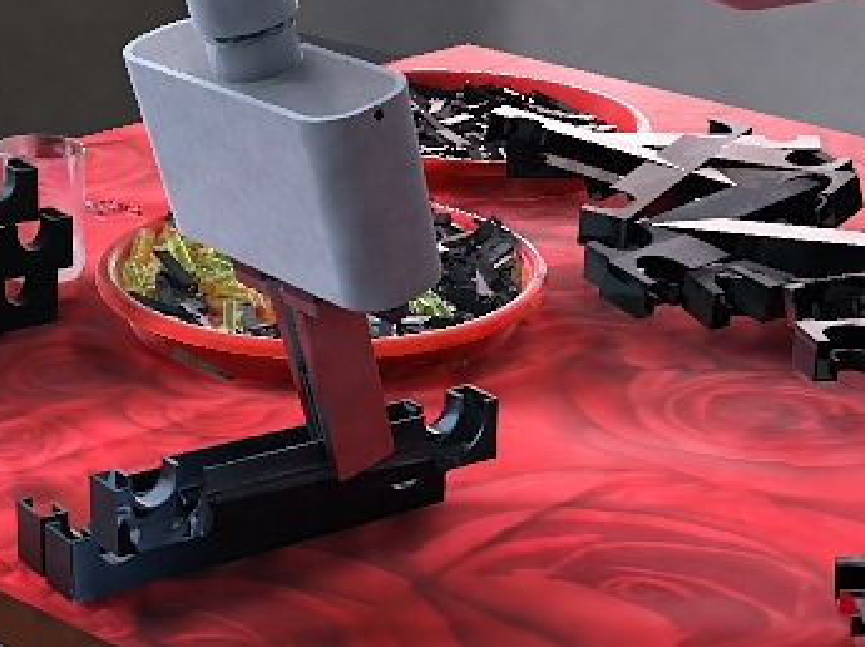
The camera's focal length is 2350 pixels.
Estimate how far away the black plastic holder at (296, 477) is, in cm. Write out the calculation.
Actual size ≈ 3.7 cm
Opposite edges: (285, 428), (304, 508)
Apparent size = √((304 - 285)² + (508 - 428)²) = 82 px
Distance = focal length · actual size / apparent size = 2350 · 3.7 / 82 = 106.0 cm
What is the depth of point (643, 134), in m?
1.490
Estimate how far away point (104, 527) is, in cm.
96.2
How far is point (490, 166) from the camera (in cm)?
152.3
